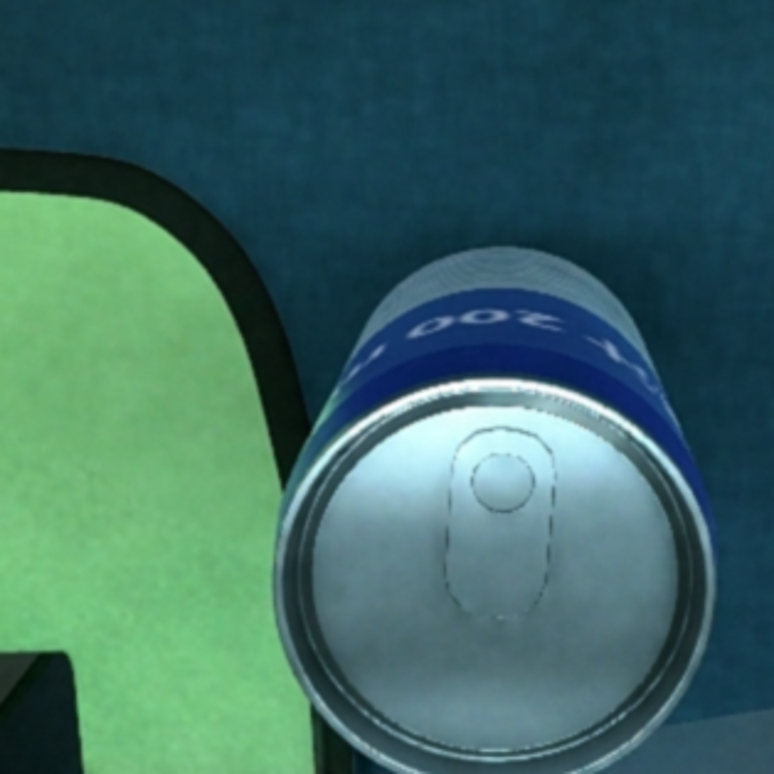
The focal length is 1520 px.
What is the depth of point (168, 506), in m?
0.28
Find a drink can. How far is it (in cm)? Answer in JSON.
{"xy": [454, 439], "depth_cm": 17.4}
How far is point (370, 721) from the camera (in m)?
0.18
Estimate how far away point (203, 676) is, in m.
0.29
